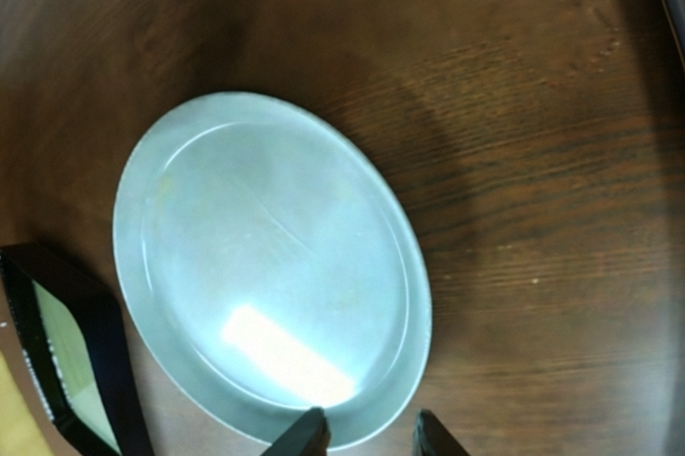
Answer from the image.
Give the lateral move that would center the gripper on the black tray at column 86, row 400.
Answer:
left by 330 mm
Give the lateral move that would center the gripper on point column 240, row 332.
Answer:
left by 75 mm
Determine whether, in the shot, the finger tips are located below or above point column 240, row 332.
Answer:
below
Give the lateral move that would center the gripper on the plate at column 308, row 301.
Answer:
left by 32 mm
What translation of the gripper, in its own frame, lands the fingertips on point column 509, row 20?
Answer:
right by 48 mm, up by 117 mm, forward by 65 mm
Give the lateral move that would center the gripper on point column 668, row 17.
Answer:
right by 96 mm
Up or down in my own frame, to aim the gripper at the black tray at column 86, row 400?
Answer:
down
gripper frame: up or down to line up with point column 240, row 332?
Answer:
down
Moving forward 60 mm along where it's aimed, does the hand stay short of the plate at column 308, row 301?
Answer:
yes
